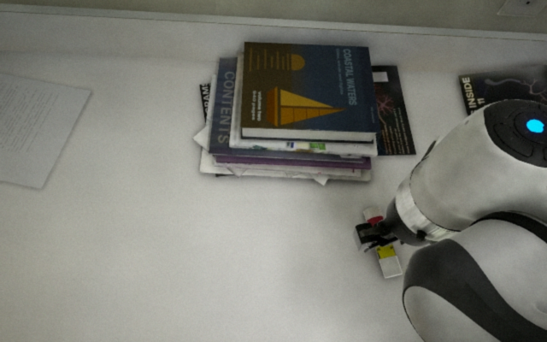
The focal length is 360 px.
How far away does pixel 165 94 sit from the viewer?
717 millimetres

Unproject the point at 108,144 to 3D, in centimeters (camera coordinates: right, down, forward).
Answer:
(-30.7, -5.0, 66.6)

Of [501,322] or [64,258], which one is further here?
[64,258]

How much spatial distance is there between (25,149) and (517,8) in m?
0.92

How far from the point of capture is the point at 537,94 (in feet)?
2.33

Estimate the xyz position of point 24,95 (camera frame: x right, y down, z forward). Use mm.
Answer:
(-486, -147, 698)

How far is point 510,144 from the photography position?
263 mm

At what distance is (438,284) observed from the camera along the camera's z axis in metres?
0.26

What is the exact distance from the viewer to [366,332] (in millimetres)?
554

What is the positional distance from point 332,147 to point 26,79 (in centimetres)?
62.0

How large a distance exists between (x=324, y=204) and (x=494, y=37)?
46.1 cm

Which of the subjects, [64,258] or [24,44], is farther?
[24,44]

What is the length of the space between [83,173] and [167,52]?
29.4 cm

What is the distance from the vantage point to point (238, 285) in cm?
57.4

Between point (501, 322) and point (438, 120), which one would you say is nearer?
point (501, 322)

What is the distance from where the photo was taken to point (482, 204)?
1.006 feet

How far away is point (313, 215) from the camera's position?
0.63 m
